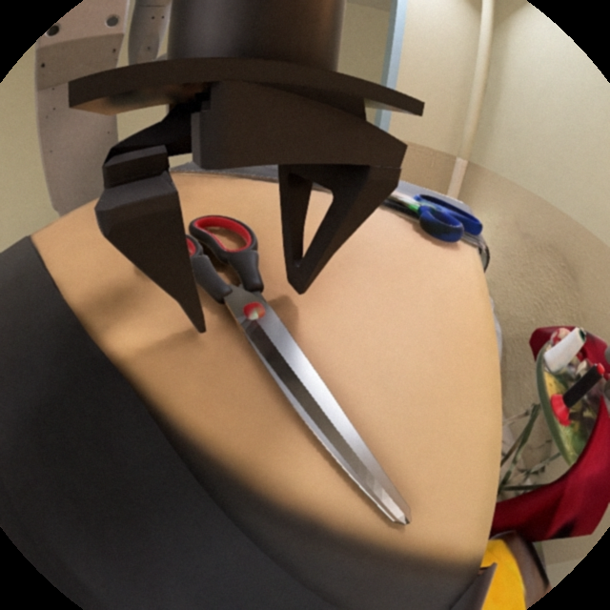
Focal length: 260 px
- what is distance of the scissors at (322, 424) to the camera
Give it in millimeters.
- 87 millimetres.
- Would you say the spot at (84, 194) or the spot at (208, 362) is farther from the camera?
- The spot at (84, 194).
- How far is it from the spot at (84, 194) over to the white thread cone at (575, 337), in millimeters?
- 1100 millimetres.
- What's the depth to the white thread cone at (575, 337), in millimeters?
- 333 millimetres.
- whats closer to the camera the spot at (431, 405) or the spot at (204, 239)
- The spot at (431, 405).
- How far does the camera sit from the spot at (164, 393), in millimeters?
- 92 millimetres.
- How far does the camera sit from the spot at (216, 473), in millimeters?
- 72 millimetres.
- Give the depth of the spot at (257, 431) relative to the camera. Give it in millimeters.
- 87 millimetres.
